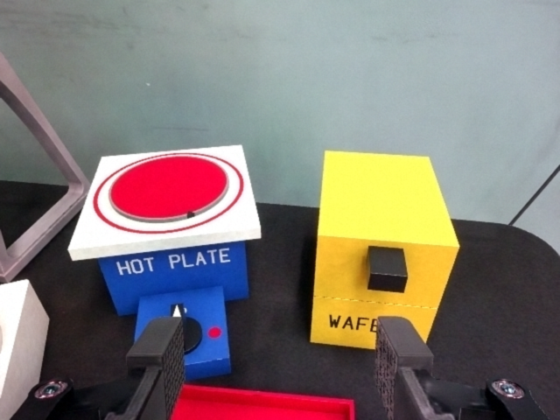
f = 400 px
The estimated distance from pixel [231, 213] to the yellow box at [368, 267] is 5.1 inches.
The range from the camera to the yellow box at [368, 267] is 10.6 inches.
From pixel [413, 62] to pixel [448, 332] it is 18.8 inches.
Pixel [448, 332] is at a depth of 14.3 inches.
In camera coordinates, pixel [30, 38] has a depth of 29.2 inches.
Out of pixel [148, 355] and pixel [223, 200], the one further from the camera is pixel [223, 200].
